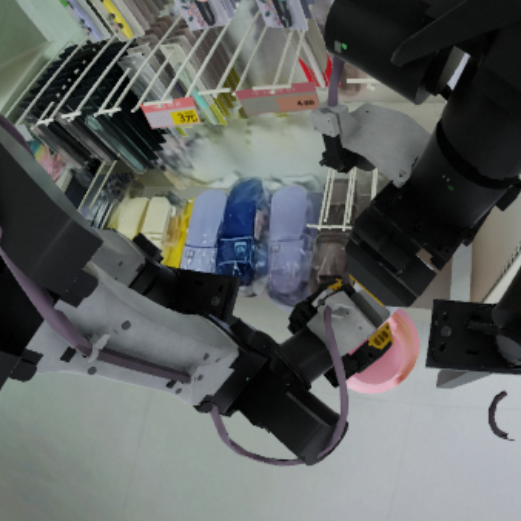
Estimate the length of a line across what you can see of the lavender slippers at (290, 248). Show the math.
Real span ≈ 34.1 cm
Edge pixels: (287, 311), (294, 186)
Apparent span = √((294 - 287)² + (311 - 186)²) = 125 px
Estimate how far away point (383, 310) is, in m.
0.354
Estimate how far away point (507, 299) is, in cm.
26.1
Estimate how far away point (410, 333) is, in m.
0.801
